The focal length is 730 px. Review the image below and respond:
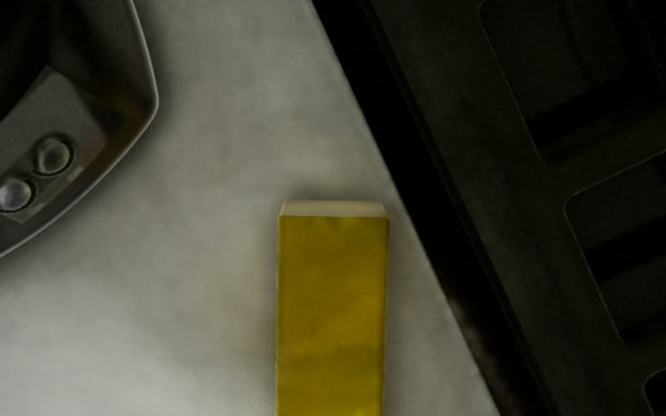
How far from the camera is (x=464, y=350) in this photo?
21.5 cm

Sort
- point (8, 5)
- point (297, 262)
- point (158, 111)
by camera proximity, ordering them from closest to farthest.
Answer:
point (8, 5) → point (297, 262) → point (158, 111)

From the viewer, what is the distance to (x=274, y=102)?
0.663ft

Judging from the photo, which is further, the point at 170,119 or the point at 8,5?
the point at 170,119

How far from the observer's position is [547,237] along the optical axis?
17.3 centimetres

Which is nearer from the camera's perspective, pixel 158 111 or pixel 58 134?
pixel 58 134

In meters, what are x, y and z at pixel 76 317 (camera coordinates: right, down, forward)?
(-0.074, 0.032, 0.212)

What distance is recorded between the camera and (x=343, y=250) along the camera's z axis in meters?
0.18

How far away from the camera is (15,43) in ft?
0.51

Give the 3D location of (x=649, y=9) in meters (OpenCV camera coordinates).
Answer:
(0.092, -0.058, 0.211)

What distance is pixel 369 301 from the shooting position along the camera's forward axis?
18.4 cm

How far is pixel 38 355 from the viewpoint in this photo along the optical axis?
0.21 metres

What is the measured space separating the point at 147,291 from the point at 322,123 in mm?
70

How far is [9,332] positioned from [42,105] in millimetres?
82

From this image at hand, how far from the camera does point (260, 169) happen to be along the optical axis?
20.5 centimetres

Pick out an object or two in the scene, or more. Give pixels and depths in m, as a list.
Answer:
- yellow block (344,250): 0.181 m

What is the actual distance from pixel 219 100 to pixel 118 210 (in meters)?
0.04

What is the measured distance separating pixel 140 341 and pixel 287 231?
0.06 metres
